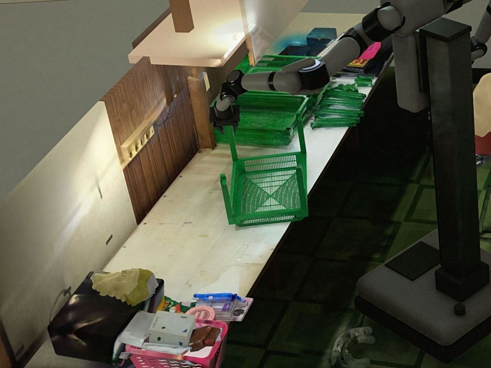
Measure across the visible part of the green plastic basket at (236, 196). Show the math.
Actual span ≈ 26.2 cm
Opposite edges: (230, 193), (307, 185)
Apparent span = √((307 − 230)² + (193 − 185)²) = 77 px
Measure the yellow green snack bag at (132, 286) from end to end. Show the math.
Actual span ≈ 18.7 cm
Opposite edges: (93, 288), (158, 286)
Apparent span = √((158 − 93)² + (288 − 286)²) = 65 px
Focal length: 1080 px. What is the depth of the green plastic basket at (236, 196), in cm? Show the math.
Depth = focal length × actual span / apparent span = 1080 × 26.2 / 77 = 367.5 cm
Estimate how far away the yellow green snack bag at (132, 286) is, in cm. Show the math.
Depth = focal length × actual span / apparent span = 1080 × 18.7 / 65 = 310.7 cm
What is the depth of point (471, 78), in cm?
347.5
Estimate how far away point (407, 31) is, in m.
3.427
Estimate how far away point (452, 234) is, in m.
3.763
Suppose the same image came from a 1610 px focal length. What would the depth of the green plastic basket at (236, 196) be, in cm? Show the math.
Depth = focal length × actual span / apparent span = 1610 × 26.2 / 77 = 547.8 cm
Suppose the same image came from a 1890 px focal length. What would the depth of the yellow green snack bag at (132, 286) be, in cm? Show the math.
Depth = focal length × actual span / apparent span = 1890 × 18.7 / 65 = 543.7 cm
